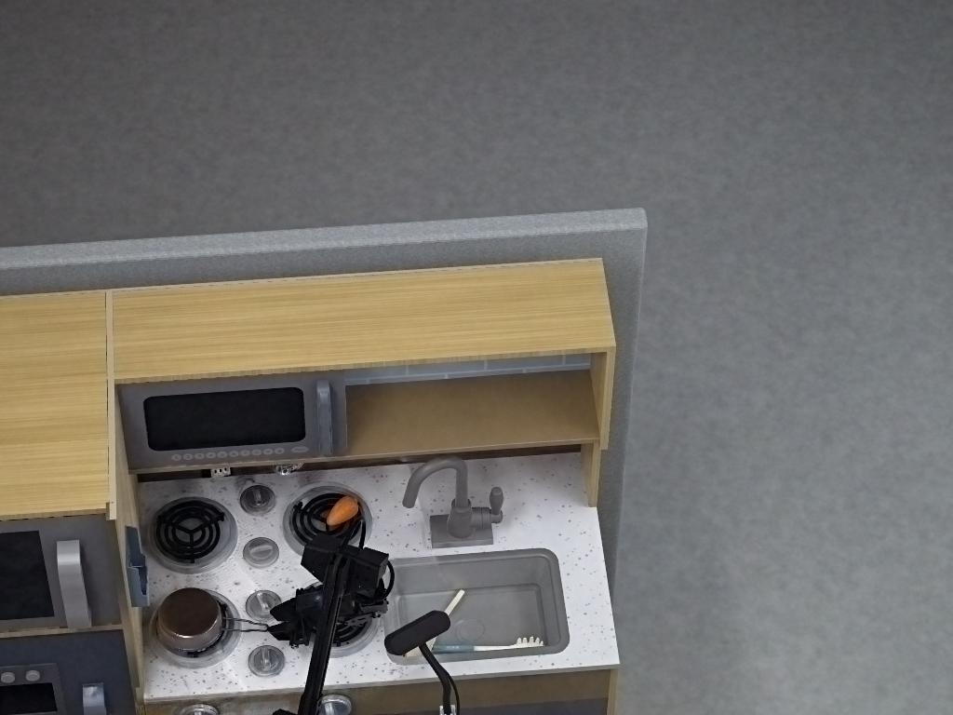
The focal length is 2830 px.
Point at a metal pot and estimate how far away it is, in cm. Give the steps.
Position in the image: (189, 616)
Endpoints: (202, 589), (216, 640)
Size in pixels = √((216 - 202)² + (640 - 589)²) = 53 px
Actual size ≈ 7.7 cm
Depth = focal length · actual size / size in pixels = 2830 · 7.7 / 53 = 411.2 cm
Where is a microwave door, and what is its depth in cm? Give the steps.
Position in the image: (282, 406)
Endpoints: (121, 426), (346, 412)
Size in pixels = √((346 - 121)² + (426 - 412)²) = 225 px
Actual size ≈ 31.1 cm
Depth = focal length · actual size / size in pixels = 2830 · 31.1 / 225 = 391.2 cm
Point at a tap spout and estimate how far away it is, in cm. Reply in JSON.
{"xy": [449, 461], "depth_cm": 406.2}
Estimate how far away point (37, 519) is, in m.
3.700
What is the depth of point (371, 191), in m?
5.459
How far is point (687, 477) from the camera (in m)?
5.043
